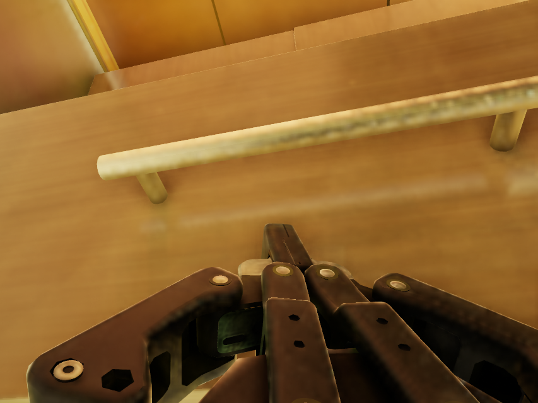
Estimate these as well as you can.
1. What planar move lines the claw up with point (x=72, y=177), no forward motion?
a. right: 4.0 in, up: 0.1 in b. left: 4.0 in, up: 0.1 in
b.
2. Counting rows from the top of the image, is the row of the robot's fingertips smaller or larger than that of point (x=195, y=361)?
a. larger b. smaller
b.
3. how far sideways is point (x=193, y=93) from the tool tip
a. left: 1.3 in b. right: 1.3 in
a.
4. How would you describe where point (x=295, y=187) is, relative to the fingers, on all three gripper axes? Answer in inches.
Right: 0.6 in, up: 0.4 in, forward: 1.5 in
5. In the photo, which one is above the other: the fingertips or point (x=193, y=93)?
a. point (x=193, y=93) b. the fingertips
a.
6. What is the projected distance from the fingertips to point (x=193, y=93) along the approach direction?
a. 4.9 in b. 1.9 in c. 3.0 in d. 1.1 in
a.
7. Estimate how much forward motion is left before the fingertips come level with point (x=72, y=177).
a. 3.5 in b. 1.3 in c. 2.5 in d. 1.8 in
a.
